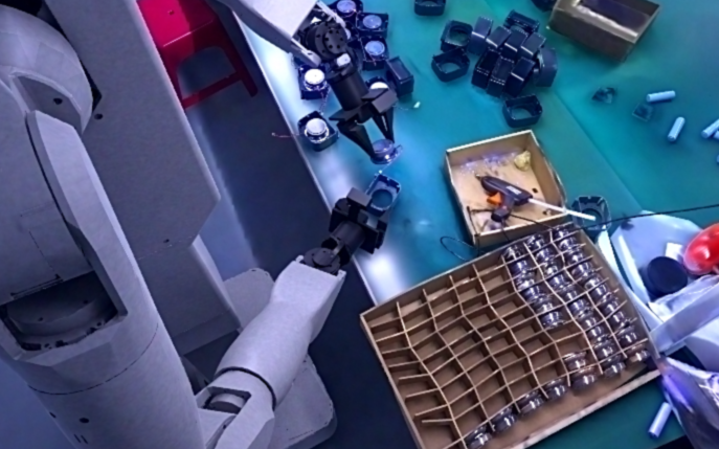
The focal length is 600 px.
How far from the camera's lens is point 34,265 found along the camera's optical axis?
40.4 centimetres

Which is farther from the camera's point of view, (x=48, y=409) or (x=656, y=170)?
(x=656, y=170)

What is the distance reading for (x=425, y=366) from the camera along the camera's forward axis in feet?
3.489

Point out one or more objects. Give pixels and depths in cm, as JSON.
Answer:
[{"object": "cardboard grid tray", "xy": [491, 349], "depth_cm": 112.1}, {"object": "dark housing", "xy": [547, 57], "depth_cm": 134.7}, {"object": "black housing", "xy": [396, 68], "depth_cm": 136.0}]

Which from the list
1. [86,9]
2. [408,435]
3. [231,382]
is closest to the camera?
[86,9]

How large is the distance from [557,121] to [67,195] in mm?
1181

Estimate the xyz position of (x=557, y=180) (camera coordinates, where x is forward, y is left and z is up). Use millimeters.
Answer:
(1193, -400, 89)

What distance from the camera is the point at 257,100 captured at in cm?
234.1

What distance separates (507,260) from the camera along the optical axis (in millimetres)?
1163

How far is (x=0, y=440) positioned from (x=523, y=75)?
1756 millimetres

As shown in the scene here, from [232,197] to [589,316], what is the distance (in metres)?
1.389

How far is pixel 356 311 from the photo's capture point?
6.387 ft

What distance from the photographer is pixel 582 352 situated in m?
1.066

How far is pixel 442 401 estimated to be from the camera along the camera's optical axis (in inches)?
41.72

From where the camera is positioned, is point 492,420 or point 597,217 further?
point 597,217

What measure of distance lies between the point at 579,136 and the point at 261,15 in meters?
0.768

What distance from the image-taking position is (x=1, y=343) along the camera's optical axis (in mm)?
434

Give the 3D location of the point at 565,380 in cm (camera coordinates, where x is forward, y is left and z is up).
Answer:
(105.8, -37.0, -27.9)
